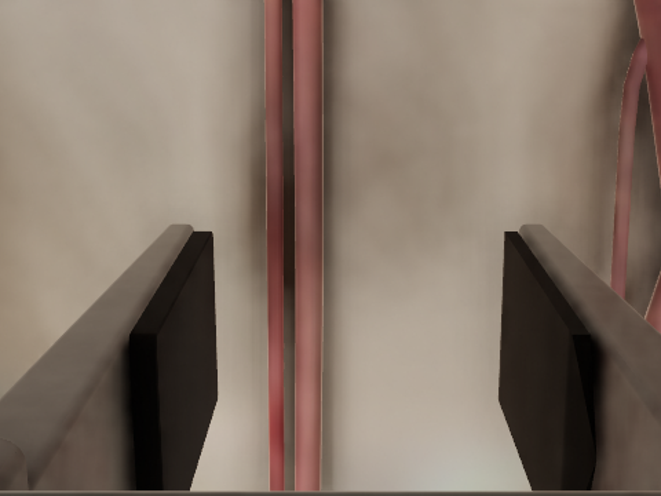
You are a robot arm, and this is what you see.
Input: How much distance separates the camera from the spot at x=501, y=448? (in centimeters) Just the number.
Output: 19.7
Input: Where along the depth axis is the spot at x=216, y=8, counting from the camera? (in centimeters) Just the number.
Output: 17.1
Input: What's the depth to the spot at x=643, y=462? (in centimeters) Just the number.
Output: 9.5
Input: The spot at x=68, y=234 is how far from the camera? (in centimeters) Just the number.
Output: 18.2
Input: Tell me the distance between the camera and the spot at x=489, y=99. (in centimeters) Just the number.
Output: 17.7
